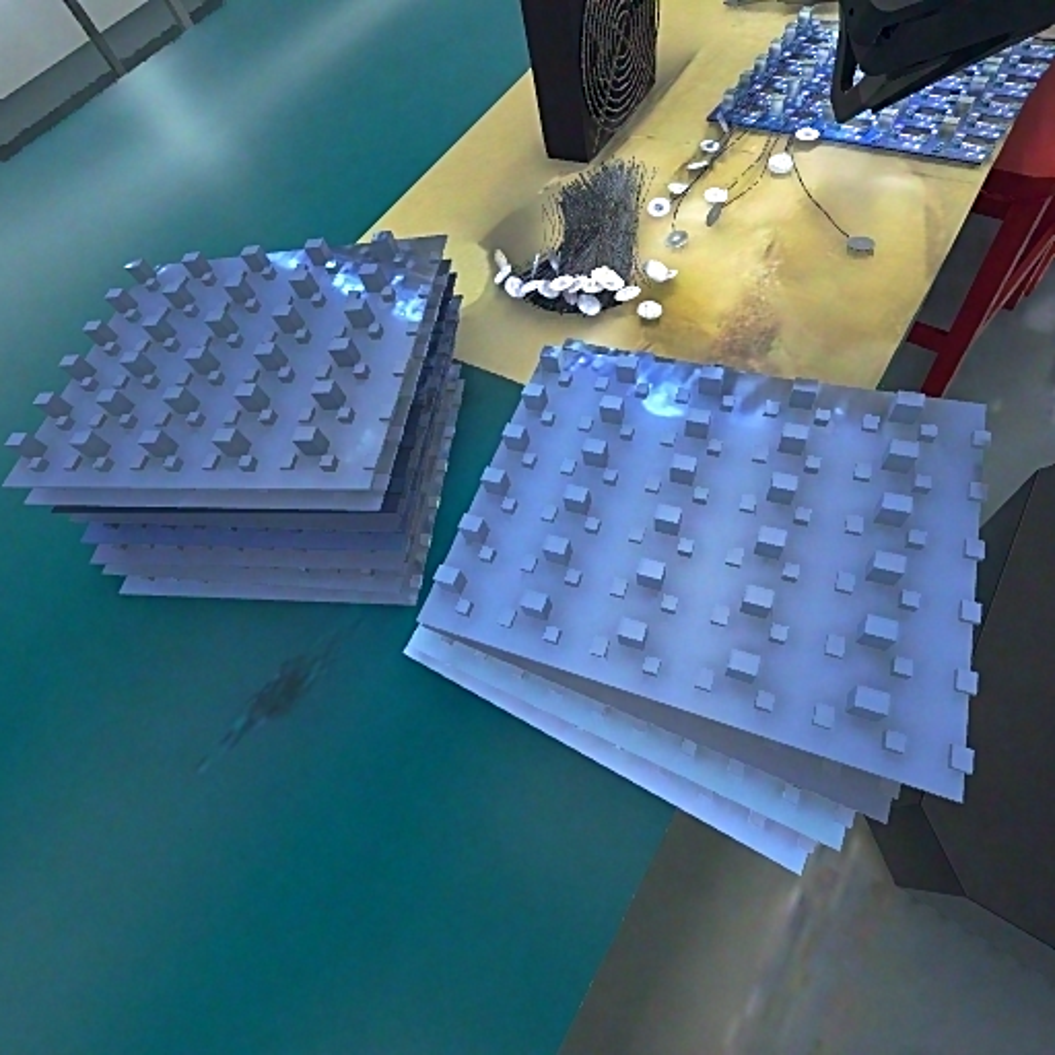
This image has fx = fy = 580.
Measured point to point, the pale blue panel at (695, 487) and the small fan at (608, 73) are 38.3 cm apart.
The breadth of the pale blue panel at (695, 487) is about 19.3 cm.
The blue circuit board panel at (891, 118) is at a depth of 38.7 cm.
